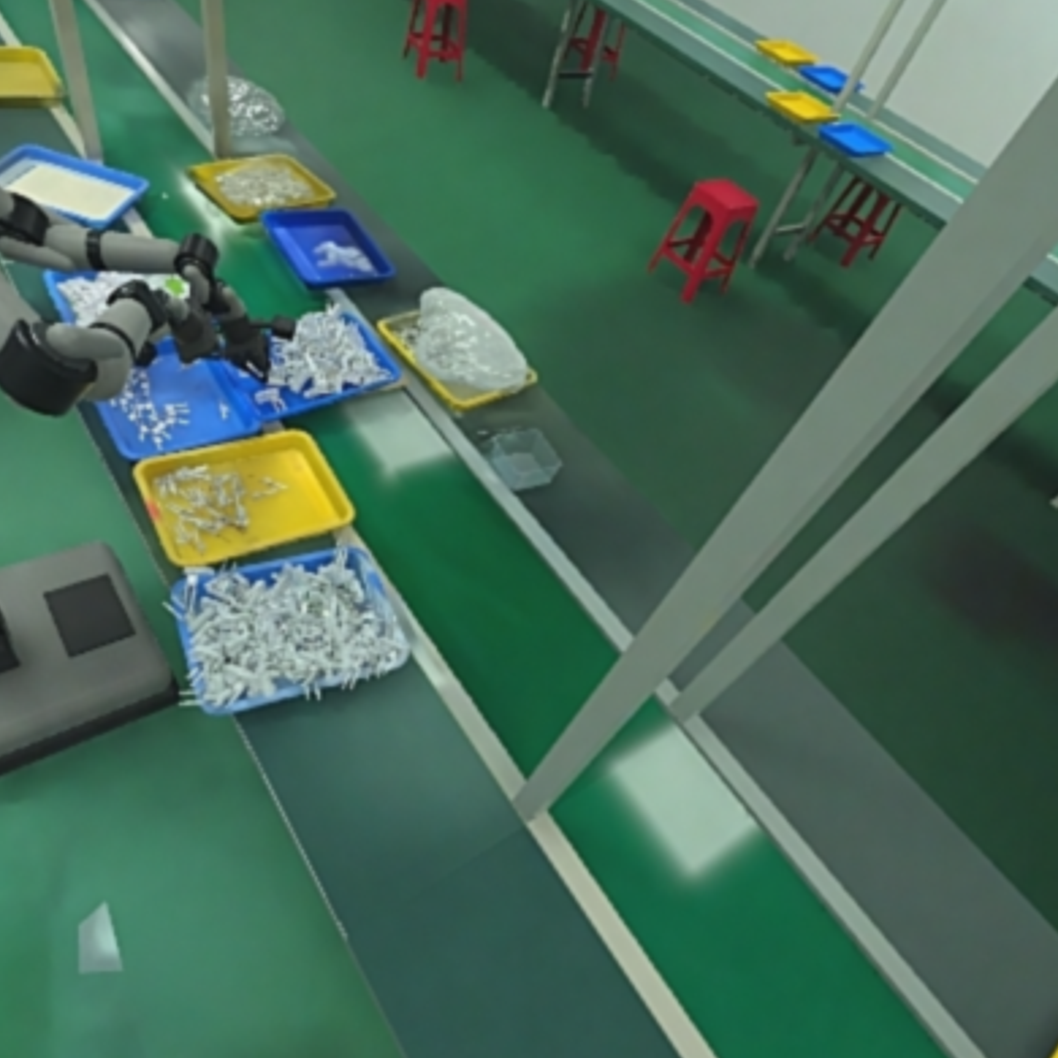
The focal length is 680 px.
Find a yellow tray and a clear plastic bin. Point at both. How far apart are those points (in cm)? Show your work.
Yellow tray: pixel (291, 522), depth ≈ 123.6 cm
Clear plastic bin: pixel (535, 462), depth ≈ 146.7 cm
Gap across the image ≈ 49.6 cm
Depth gap = 146.7 - 123.6 = 23.1 cm
Straight-line distance = √(gap across the image² + depth gap²) = √(49.6² + 23.1²) = 54.7 cm
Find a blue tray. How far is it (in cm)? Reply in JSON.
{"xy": [202, 416], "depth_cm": 134.1}
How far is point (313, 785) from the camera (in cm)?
97.8
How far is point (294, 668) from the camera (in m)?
1.003
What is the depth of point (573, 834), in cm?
102.7
